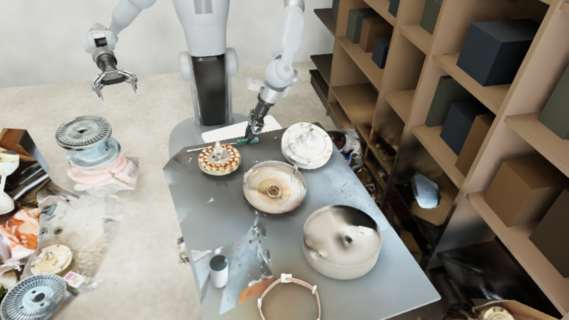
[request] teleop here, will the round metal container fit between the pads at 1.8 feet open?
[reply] Yes.
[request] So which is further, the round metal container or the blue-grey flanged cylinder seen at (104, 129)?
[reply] The blue-grey flanged cylinder.
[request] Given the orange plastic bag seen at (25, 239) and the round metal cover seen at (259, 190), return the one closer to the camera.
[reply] The round metal cover.
